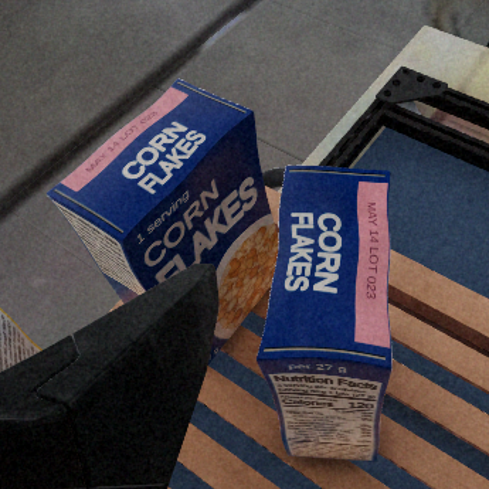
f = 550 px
Any idea how wide the blue cereal box at (335,326) is? Tell me briefly. 3.6 centimetres wide.
What's the depth of the blue cereal box at (335,326) in this frame? Tell me briefly. Close to 16.3 centimetres.
